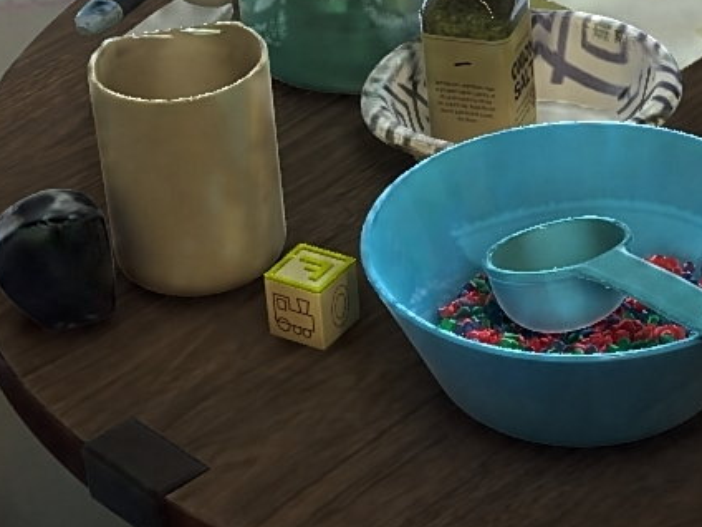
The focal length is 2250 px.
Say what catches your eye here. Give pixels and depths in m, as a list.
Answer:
- beige cup [181, 116]: 0.942 m
- blue measuring cup [570, 259]: 0.948 m
- blue bowl [404, 231]: 0.936 m

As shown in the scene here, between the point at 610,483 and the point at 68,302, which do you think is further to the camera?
the point at 68,302

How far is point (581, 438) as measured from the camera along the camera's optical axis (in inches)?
34.43

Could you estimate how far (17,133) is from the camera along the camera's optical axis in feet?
3.731

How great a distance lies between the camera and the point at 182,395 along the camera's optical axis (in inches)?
36.96

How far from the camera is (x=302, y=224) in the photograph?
3.426 ft

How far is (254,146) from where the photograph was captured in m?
0.968

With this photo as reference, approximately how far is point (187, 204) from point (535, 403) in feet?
0.637

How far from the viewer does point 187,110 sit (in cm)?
94.1

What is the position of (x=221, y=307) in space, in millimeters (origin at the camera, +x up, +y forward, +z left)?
(-19, 992, 57)

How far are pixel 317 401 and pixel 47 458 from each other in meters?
1.079

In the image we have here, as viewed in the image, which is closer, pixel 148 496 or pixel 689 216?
pixel 148 496

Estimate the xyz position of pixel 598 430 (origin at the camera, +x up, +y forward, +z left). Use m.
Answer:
(-0.064, 0.869, -0.096)

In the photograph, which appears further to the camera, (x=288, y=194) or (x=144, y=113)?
(x=288, y=194)

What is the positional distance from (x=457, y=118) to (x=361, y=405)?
18.6cm

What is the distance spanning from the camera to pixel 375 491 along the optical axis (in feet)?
2.876

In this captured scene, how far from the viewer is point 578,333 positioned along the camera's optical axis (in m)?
0.925

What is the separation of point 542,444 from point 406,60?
26.9 centimetres
